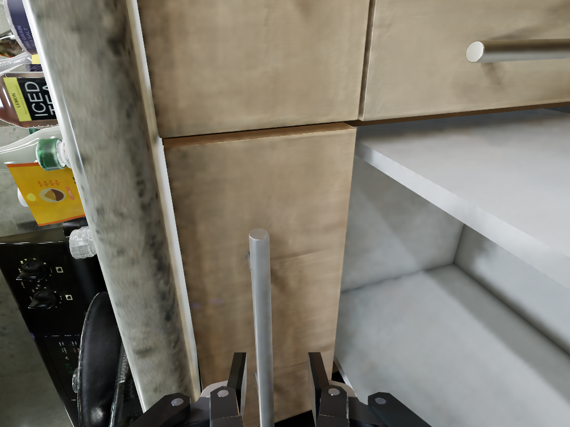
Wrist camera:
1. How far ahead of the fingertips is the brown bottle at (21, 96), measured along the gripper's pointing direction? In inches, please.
about 5 inches
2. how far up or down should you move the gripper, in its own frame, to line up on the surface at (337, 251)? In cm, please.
up 6 centimetres
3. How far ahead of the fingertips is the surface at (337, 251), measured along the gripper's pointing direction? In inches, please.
about 2 inches
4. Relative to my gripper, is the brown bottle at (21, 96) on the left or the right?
left
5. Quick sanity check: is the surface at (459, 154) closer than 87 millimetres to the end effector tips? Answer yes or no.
no
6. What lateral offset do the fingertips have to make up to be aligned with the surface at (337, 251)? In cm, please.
right 5 centimetres
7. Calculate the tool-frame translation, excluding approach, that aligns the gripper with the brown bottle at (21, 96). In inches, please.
left 11 inches, up 8 inches
